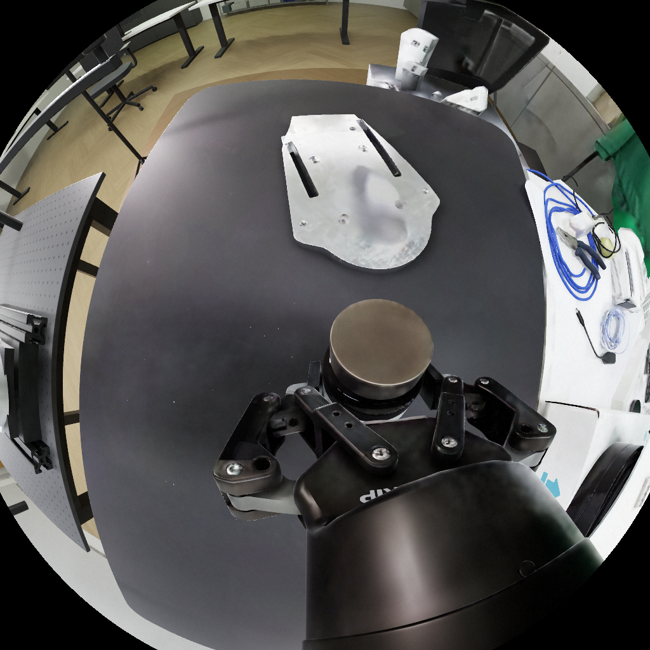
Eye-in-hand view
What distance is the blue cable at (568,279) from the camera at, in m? 0.303 m
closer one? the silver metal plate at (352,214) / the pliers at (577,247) the silver metal plate
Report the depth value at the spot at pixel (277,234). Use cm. 28.5 cm
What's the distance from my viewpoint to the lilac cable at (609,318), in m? 0.289 m
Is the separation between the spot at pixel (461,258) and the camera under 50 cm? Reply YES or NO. YES
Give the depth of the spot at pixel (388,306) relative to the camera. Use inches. 5.5 in
